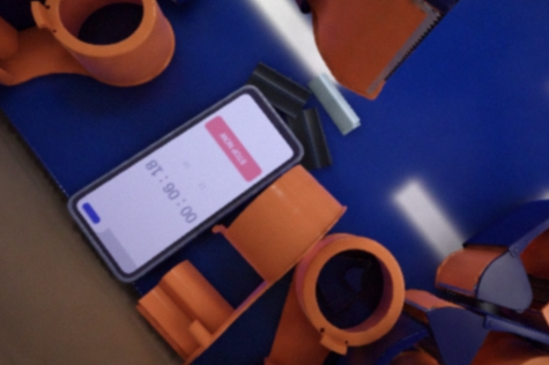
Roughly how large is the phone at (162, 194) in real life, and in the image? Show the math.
Physical size ≈ 17.4 cm
Edge pixels: (93, 245), (277, 112)
Size in pixels = √((277 - 93)² + (245 - 112)²) = 227 px
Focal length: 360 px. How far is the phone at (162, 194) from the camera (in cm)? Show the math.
Depth = focal length × physical size / size in pixels = 360 × 17.4 / 227 = 27.6 cm
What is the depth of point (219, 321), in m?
0.262
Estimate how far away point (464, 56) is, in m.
0.365
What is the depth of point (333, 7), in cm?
12.0
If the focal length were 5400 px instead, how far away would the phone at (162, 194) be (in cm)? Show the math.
Depth = focal length × physical size / size in pixels = 5400 × 17.4 / 227 = 413.9 cm
